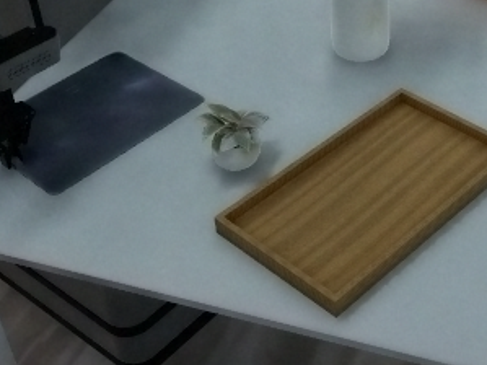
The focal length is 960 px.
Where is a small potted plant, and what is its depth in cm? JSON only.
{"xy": [238, 134], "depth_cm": 120.9}
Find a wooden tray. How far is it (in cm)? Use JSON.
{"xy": [352, 289], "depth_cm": 104.0}
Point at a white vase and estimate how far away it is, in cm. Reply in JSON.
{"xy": [370, 35], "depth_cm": 141.4}
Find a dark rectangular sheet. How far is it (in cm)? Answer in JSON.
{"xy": [119, 92], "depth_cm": 139.5}
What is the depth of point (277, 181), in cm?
119.3
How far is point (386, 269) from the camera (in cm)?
108.2
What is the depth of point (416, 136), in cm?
128.0
